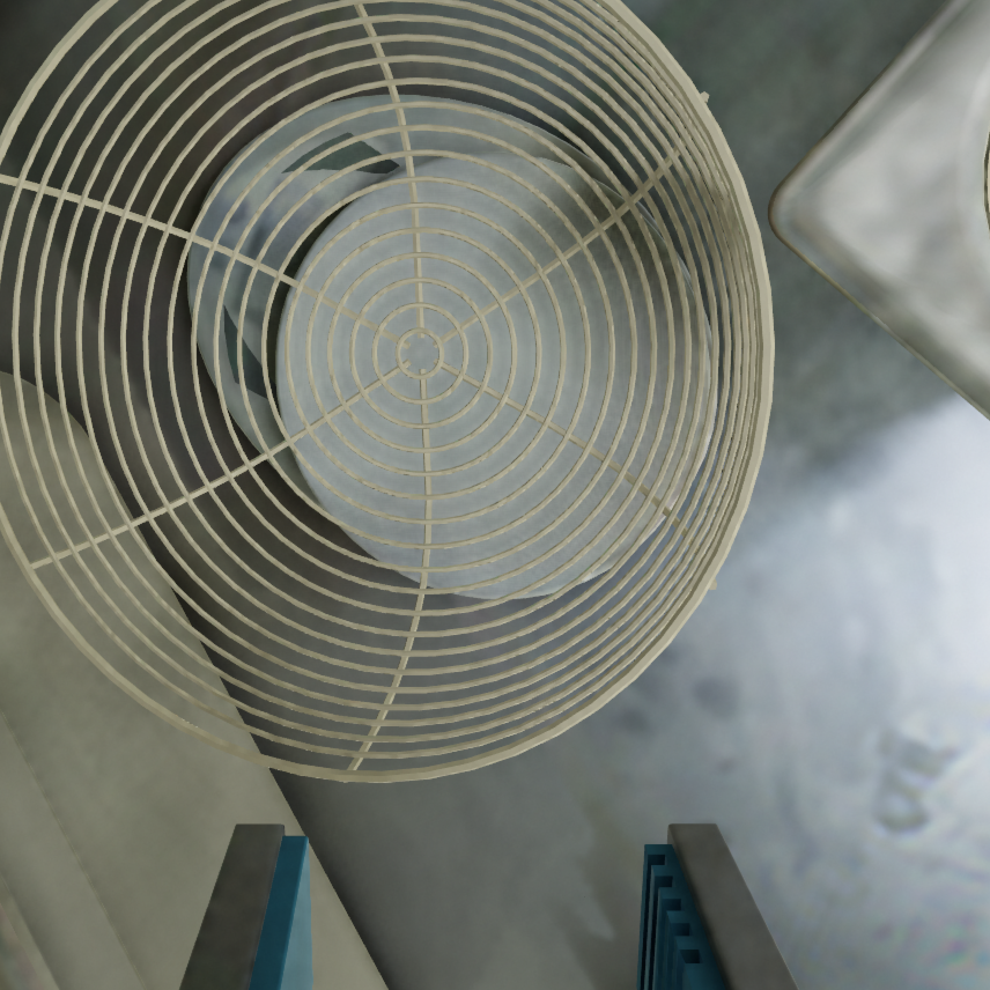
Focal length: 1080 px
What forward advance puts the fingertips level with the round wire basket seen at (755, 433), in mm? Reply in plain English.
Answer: The approach depth from the fingertips to the round wire basket seen at (755, 433) is about 61 mm.
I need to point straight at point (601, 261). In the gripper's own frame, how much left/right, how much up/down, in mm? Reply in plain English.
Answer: The sideways and vertical offset from the gripper's axis to point (601, 261) is 34 mm to the right and 68 mm up.
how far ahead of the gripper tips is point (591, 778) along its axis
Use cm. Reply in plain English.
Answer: Counting only the direction the gripper points, point (591, 778) is ahead of the jaw tips by 15.3 cm.
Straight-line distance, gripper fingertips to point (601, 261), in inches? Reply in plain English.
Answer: The distance separating point (601, 261) from the fingertips is 6.2 in.
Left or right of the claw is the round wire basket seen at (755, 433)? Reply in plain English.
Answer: Aligning the TCP with the round wire basket seen at (755, 433) requires a shift to the right.
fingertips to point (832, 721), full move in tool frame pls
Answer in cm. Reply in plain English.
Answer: The hand-frame displacement from the fingertips to point (832, 721) is 9.8 cm to the right, 4.9 cm down and 13.8 cm forward.
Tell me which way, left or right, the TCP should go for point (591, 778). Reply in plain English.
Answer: Measured against the claw, point (591, 778) lies right.
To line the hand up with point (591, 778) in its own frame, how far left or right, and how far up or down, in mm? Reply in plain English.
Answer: The alignment correction needed for point (591, 778) in the end effector's frame is 40 mm to the right and 75 mm down.
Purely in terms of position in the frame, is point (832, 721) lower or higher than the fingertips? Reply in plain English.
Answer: Point (832, 721) is higher in the frame.
